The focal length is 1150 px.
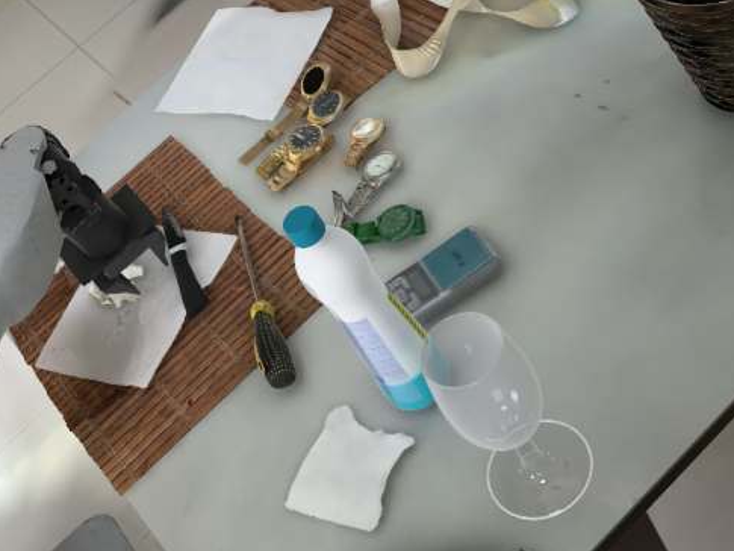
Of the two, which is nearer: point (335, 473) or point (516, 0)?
point (335, 473)

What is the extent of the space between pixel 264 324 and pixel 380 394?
0.156m

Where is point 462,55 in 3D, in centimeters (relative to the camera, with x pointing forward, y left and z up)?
(135.8, -11.3, 26.1)

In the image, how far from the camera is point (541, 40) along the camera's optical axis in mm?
1317

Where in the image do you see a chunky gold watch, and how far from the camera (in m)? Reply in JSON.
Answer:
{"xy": [304, 156], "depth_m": 1.326}

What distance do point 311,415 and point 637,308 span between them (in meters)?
0.333

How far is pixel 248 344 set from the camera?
4.012ft

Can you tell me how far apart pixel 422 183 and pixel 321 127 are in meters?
0.168

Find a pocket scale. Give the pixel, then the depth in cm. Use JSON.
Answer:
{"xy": [422, 286], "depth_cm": 114.8}

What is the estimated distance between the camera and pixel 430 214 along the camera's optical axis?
48.37 inches

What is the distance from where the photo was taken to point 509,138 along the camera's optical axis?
1.246m

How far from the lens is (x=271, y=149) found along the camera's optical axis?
140.2cm

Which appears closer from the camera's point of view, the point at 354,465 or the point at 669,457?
the point at 669,457

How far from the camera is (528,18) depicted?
4.326ft

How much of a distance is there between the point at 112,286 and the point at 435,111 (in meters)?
0.415

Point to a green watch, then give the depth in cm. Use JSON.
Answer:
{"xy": [406, 223], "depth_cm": 121.3}

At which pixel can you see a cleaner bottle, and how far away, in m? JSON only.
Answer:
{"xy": [394, 351], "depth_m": 1.014}

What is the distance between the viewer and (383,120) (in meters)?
1.348

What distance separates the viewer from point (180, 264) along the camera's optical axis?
1.322 metres

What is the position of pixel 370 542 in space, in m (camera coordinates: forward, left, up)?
(1.025, -0.003, -0.237)

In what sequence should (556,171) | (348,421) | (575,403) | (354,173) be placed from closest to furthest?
(575,403) < (348,421) < (556,171) < (354,173)
